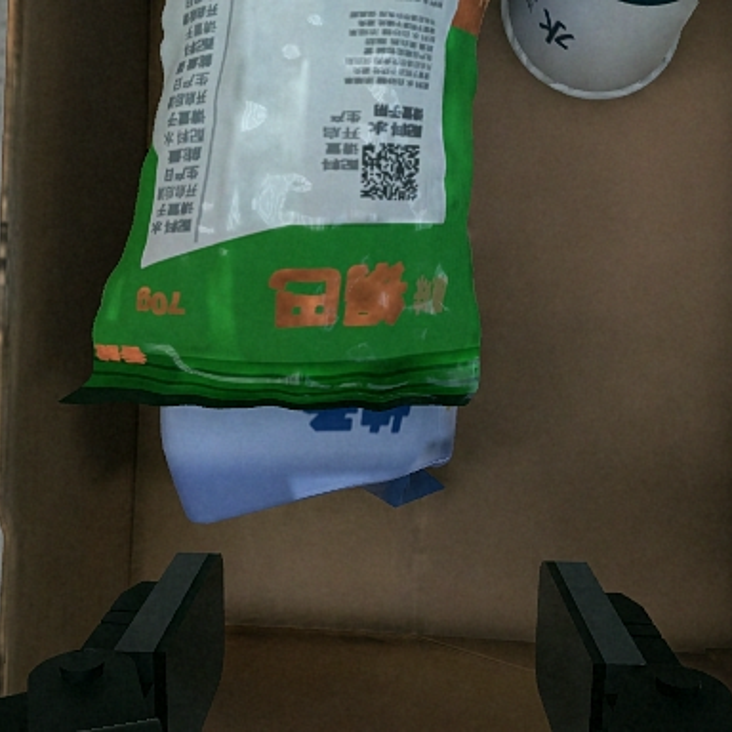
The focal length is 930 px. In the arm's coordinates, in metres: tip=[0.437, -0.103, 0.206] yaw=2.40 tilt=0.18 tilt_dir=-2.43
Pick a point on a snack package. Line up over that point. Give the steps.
Snack package: at (366, 136)
Going straight down, the gripper lands at: (372, 490)
Offset right in the image ≈ -0.004 m
Offset up in the image ≈ 0.099 m
Image right, in the arm's axes = (cos(yaw), sin(yaw)) = (cos(2.40), sin(2.40)) = (-0.737, 0.675)
Image up, in the arm's axes = (-sin(yaw), cos(yaw)) = (-0.675, -0.737)
Move = offset right × image right + offset up × image up = -0.004 × (-0.737, 0.675) + 0.099 × (-0.675, -0.737) = (-0.064, -0.076) m
Goal = tip + move = (0.437, -0.103) + (-0.064, -0.076) = (0.373, -0.179) m
Length of the move = √((-0.064)² + (-0.076)²) = 0.099 m
Already lined up (within 0.02 m)? 0.099 ≥ 0.02, so no
